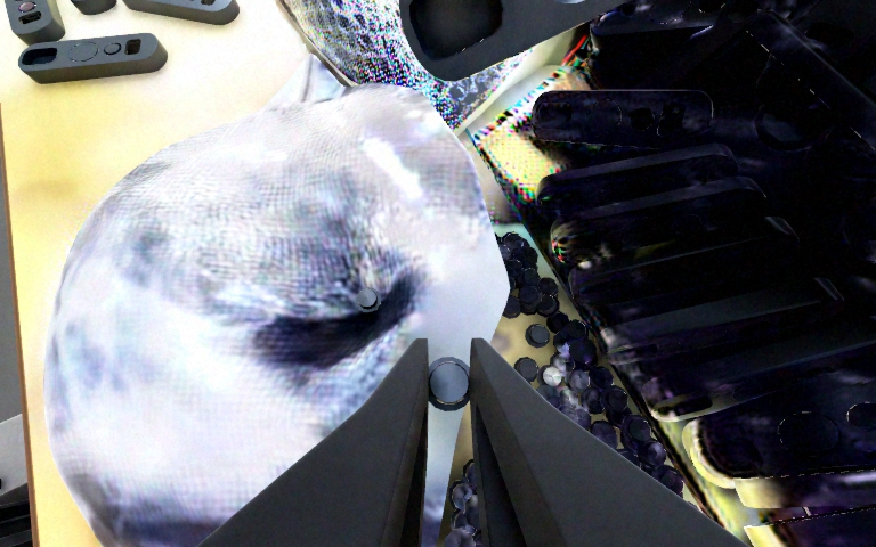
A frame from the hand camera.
Query: how much do we translate the arm in the plane at right angles to the fingers to target the small dark disc located at (617, 409)
(in m) A rough figure will do. Number only. Positive means right and up.
Result: +0.08, -0.08
Query: In the direction the fingers point, how far is the small dark disc located at (617, 409) ahead of the jaws in m? A rough figure will do. Number only.
Result: 0.05
Query: How much further along its pointing direction must the tool tip go to reach the level of the dark grey housing located at (34, 64) in m? A rough figure will do. Number only.
Result: 0.21
